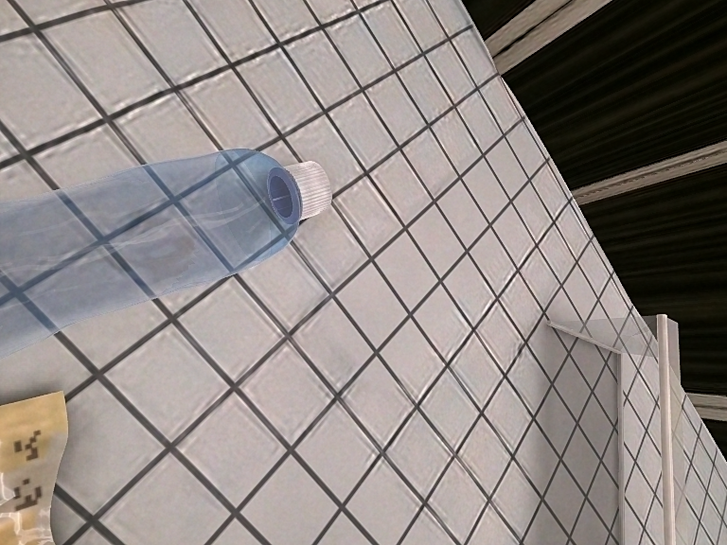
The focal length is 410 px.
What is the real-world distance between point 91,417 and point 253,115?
0.17 meters

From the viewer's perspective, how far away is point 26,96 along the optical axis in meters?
0.18

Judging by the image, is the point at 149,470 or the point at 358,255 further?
the point at 358,255

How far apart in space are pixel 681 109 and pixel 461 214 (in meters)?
0.70

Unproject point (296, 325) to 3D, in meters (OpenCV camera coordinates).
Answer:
(-0.038, 0.031, 0.236)

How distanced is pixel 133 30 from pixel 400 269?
0.663 feet

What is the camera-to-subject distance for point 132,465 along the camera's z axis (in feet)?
0.60

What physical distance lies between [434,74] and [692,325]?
0.88 m

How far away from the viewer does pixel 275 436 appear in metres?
0.22

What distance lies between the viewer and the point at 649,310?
93.7cm

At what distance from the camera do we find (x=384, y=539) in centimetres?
24.6

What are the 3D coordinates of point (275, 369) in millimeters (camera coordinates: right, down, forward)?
(-48, 53, 226)

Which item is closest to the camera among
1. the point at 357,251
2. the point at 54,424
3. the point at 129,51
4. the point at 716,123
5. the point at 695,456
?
the point at 54,424

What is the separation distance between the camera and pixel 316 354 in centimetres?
24.0

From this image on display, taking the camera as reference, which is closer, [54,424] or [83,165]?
[54,424]

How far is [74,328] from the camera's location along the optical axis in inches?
7.11

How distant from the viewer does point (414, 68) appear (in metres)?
0.32
